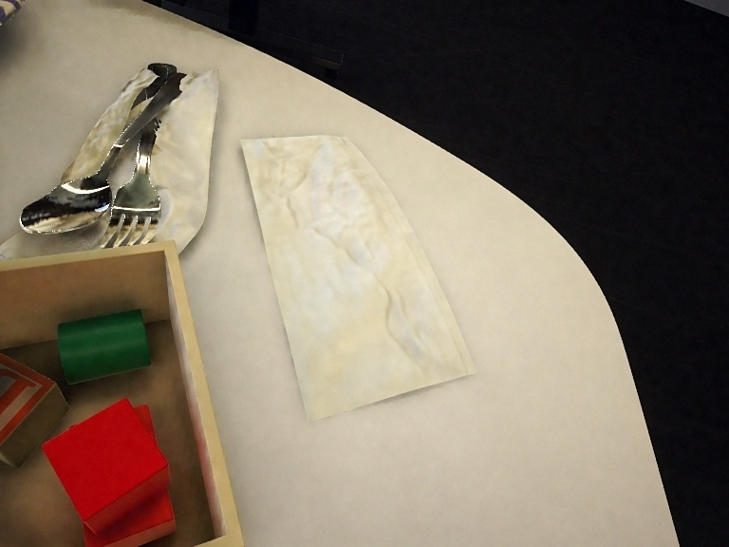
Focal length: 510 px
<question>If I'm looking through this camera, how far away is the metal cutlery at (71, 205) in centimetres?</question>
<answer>29.0 cm.</answer>
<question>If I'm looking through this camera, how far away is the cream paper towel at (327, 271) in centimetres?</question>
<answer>31.6 cm.</answer>
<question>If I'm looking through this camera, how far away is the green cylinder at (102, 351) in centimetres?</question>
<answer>22.4 cm.</answer>
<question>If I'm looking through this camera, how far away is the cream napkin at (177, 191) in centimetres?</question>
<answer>31.2 cm.</answer>
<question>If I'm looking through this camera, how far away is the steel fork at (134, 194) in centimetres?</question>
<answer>30.3 cm.</answer>
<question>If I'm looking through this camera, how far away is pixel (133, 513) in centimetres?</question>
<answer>19.0 cm.</answer>
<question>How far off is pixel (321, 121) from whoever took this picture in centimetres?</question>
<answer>39.7 cm.</answer>
